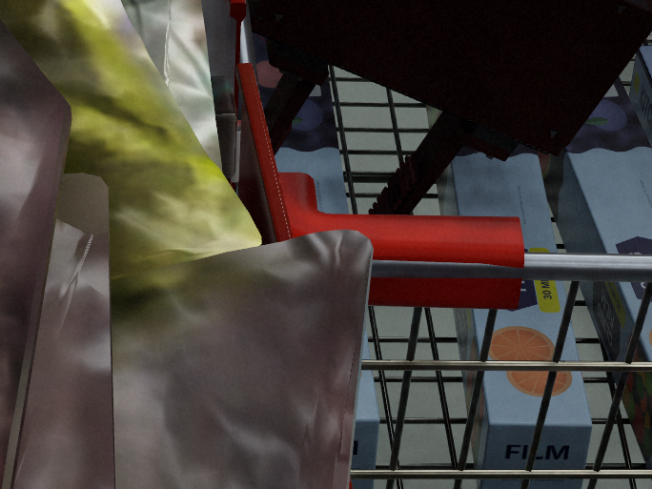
**Out of the shopping cart @ (439, 262) and the spot at pixel (587, 122), which is closer in?
[A] the shopping cart @ (439, 262)
[B] the spot at pixel (587, 122)**
A

**How far is the spot at pixel (284, 144) from me, looking through this camera?
[A] 0.506 meters
[B] 2.102 meters
[C] 1.032 meters**
C

**Tell me which of the spot at pixel (592, 148) and the spot at pixel (176, 429) is more distant from the lens.
[A] the spot at pixel (176, 429)
[B] the spot at pixel (592, 148)**
B

**Depth to the spot at pixel (171, 232), please.
[A] 1.706 meters
[B] 0.233 meters
[C] 0.879 meters
[D] 0.453 meters**
D

**What's the z-distance of the spot at pixel (243, 388) from the camera?
[A] 0.107 meters
[B] 0.421 meters
[C] 0.835 meters
[D] 0.212 meters**
B

**Is the spot at pixel (314, 358) more distant from the camera than 0.6 meters?
[A] No
[B] Yes**
A

**In three-dimensional space, how far apart are the spot at pixel (592, 148) and the spot at pixel (176, 429)?
[A] 0.416 meters
[B] 0.656 meters
[C] 1.034 meters**
B

